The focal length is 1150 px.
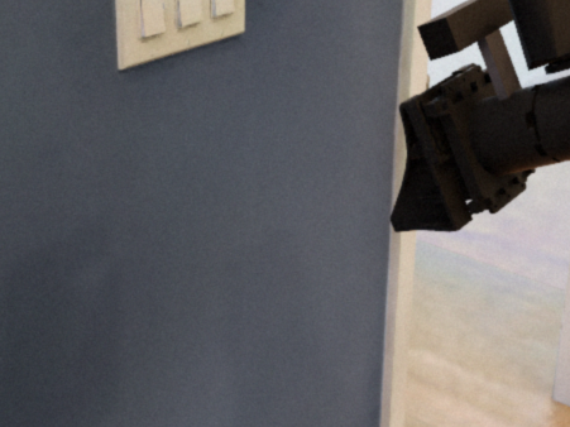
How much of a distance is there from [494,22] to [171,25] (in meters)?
0.34

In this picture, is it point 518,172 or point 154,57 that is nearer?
point 518,172

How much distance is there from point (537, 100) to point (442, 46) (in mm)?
74

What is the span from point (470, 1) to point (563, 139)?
0.12 metres

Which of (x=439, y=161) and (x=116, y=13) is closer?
(x=439, y=161)

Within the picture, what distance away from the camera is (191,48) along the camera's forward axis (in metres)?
1.06

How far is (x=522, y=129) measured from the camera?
30.81 inches

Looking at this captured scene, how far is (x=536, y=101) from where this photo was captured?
2.550 ft

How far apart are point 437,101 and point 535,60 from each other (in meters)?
0.08

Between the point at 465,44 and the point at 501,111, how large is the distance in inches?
2.21

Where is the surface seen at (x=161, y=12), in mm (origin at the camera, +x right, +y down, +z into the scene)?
(-108, -176, 1006)

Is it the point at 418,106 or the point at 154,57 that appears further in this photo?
the point at 154,57

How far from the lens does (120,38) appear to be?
98.5 cm

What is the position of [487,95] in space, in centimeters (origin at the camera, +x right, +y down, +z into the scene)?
(14.7, -8.6, 83.7)

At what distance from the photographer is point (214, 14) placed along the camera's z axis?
1062 millimetres

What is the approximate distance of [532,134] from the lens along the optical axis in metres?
0.78

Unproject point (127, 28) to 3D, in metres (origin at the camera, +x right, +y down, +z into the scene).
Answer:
(-0.134, -0.158, 0.984)

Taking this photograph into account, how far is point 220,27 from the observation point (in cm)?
107.8

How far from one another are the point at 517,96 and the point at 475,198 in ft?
0.26

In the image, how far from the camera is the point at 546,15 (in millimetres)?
744

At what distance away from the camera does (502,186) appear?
2.734ft
